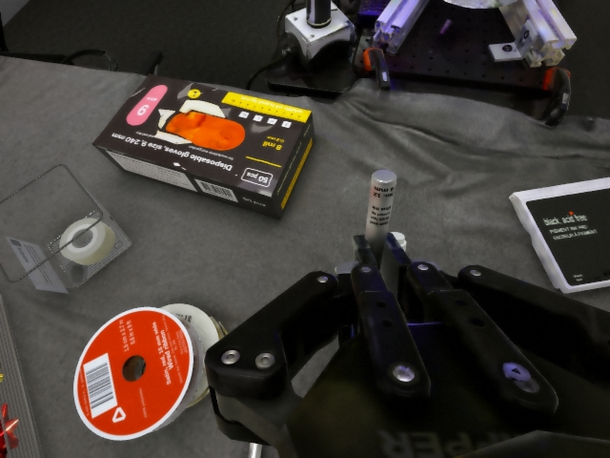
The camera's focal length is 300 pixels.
The black glove box at 213,150 vs the red ribbon spool at 107,411: is the first one nearer the camera? True or false? False
I'd like to know the distance between the black glove box at 213,150 and the clear case at 22,220. Reply in plain English. They're about 228 mm apart.
What is the distance between the red ribbon spool at 107,411 and the silver marker at 377,233, measured point to point? Reply in plain English. The distance is about 257 mm.
please estimate depth for the clear case at 22,220
Reply in plain English. About 344 mm from the camera.
camera to the silver marker at 377,233 distance pls
Reply in plain English. Maybe 151 mm.
Along the viewing direction, how far away is point 218,274? Reply in plain English. Close to 355 mm.
What's the camera depth reading for point 547,377? Reply in plain English. Looks like 75 mm.
